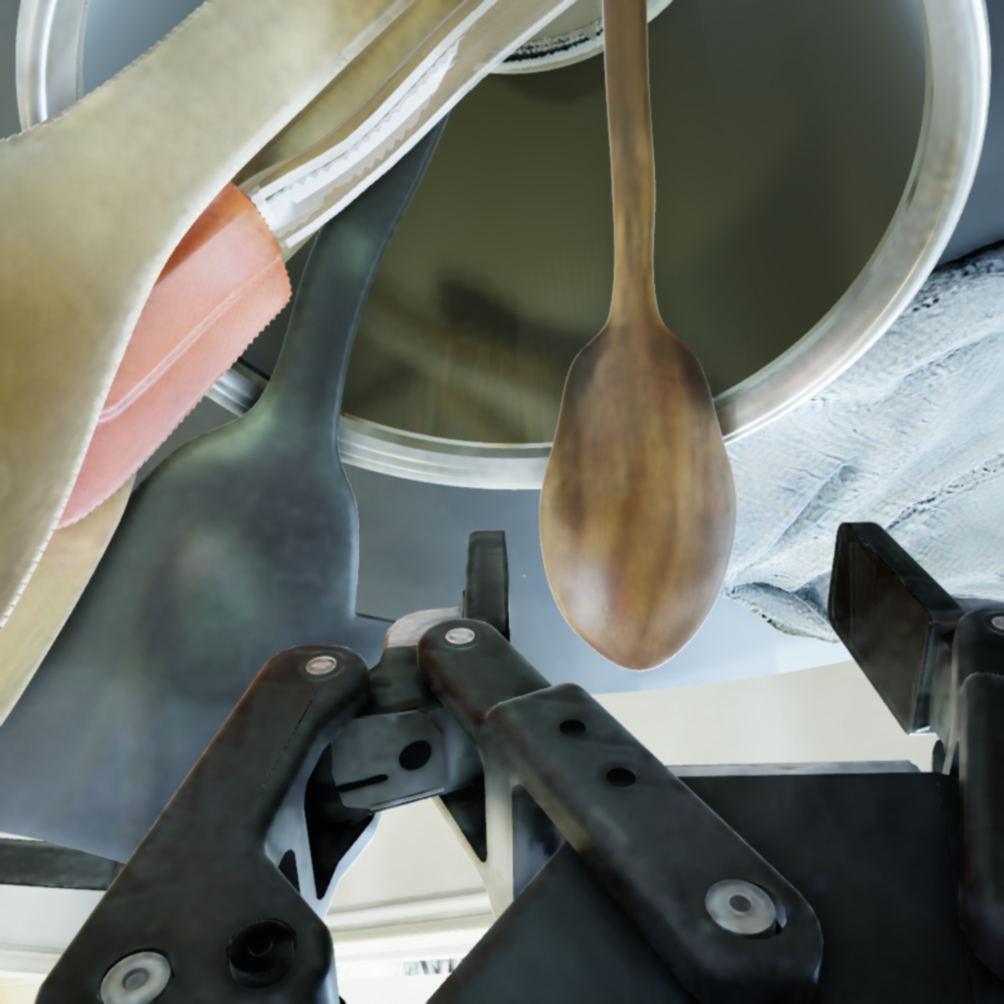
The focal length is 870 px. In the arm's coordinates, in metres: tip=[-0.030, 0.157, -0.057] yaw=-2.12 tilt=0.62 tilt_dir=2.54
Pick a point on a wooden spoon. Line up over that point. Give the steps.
Wooden spoon: at (643, 405)
Spot straight below the gripper: (660, 521)
Error right in the picture ≈ -0.004 m
Error up in the picture ≈ 0.012 m
Picture right, in the arm's axes = (cos(yaw), sin(yaw)) = (cos(-2.12), sin(-2.12)) = (-0.522, -0.853)
Picture up, in the arm's axes = (-sin(yaw), cos(yaw)) = (0.853, -0.522)
Move = error right · picture right + error up · picture up = -0.004 · (-0.522, -0.853) + 0.012 · (0.853, -0.522) = (0.012, -0.003) m
Target = tip + move = (-0.030, 0.157) + (0.012, -0.003) = (-0.018, 0.154) m
Length of the move = √(0.012² + (-0.003)²) = 0.012 m
Lined up before moving (within 0.02 m)? 0.012 < 0.02, so yes
